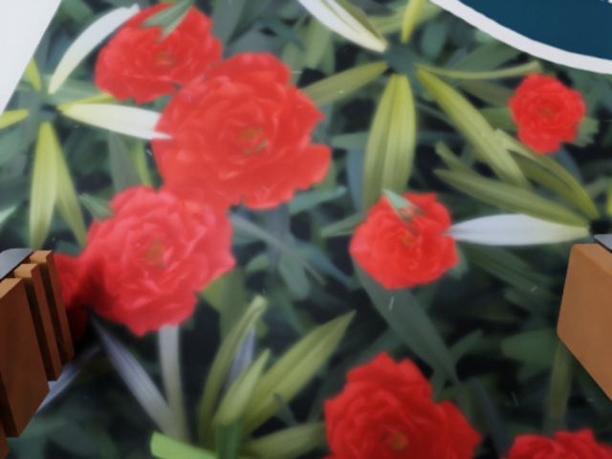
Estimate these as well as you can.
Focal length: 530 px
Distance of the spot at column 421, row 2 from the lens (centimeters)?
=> Depth: 8.6 cm.
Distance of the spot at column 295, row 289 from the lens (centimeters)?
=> Depth: 7.8 cm.
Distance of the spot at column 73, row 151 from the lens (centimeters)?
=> Depth: 8.3 cm.
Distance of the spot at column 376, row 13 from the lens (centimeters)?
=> Depth: 8.6 cm.
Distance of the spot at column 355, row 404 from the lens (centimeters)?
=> Depth: 7.6 cm.
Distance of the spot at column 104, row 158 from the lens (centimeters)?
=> Depth: 8.2 cm.
